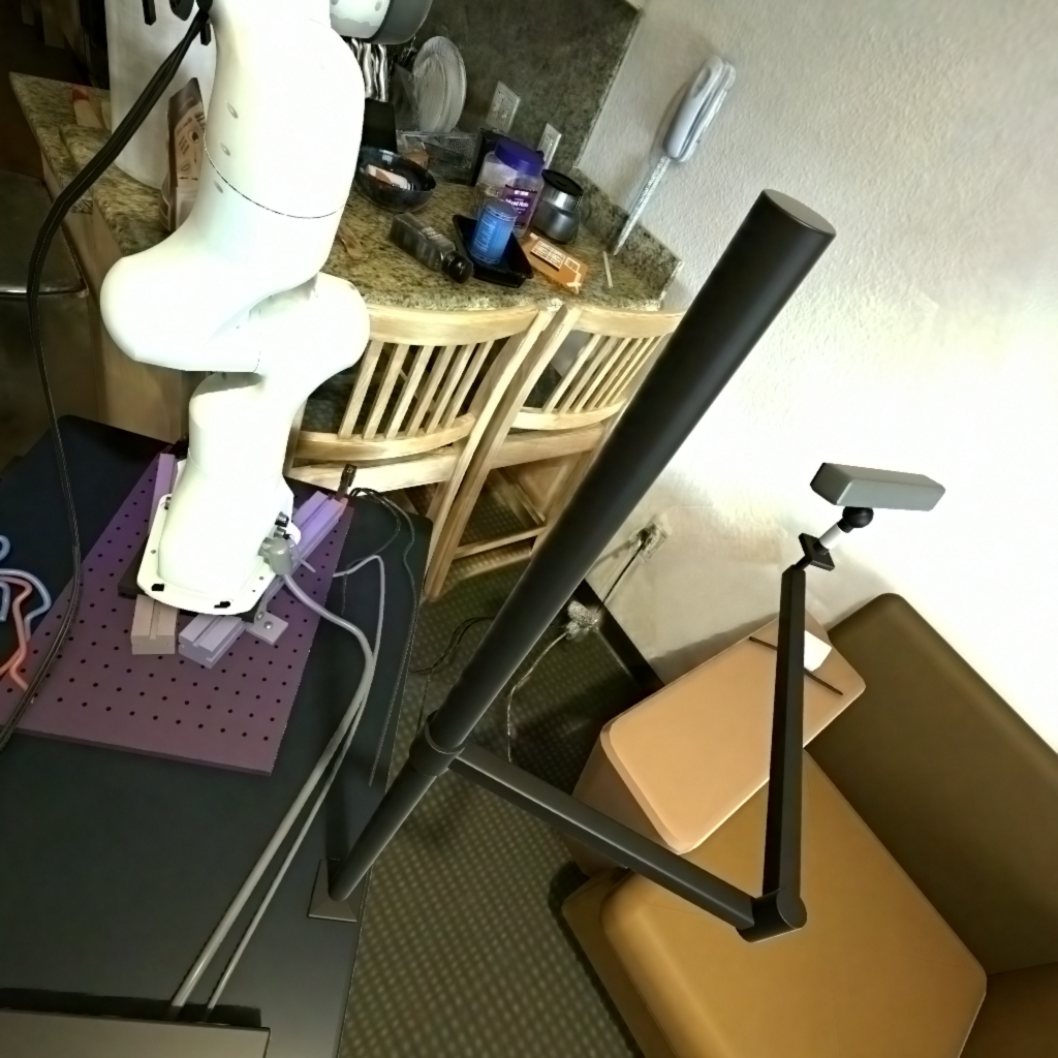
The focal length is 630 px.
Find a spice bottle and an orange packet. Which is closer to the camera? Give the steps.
Spice bottle: at (429, 248), depth ≈ 122.0 cm
Orange packet: at (534, 251), depth ≈ 143.5 cm
Comparison: 122.0 < 143.5
Answer: spice bottle
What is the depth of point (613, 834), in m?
0.424
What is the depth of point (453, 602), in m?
1.945
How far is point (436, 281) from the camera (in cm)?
123.1
